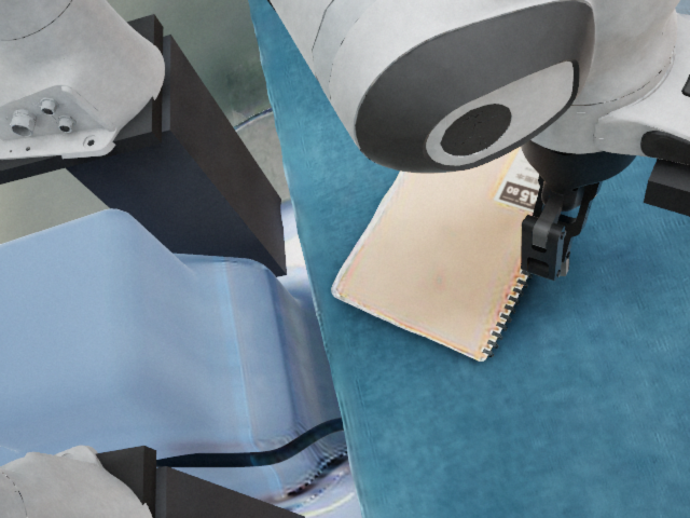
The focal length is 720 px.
1. Please report the distance between the lens and the spot at (x=30, y=118).
A. 0.749m B. 0.246m C. 0.430m D. 0.141m
A.
2. Identify whichever of the spot at (x=396, y=253) and the spot at (x=547, y=186) lies farther from the camera.
A. the spot at (x=547, y=186) B. the spot at (x=396, y=253)
B.
3. Does the camera see the spot at (x=207, y=492) from a shorter distance than the spot at (x=203, y=181)?
A. No B. Yes
B.
4. Farther one, the spot at (x=177, y=177) or the spot at (x=515, y=277)?
A. the spot at (x=177, y=177) B. the spot at (x=515, y=277)
A.
5. What distance is there between the spot at (x=30, y=118) and the spot at (x=396, y=253)?
A. 0.413m B. 0.201m
A.
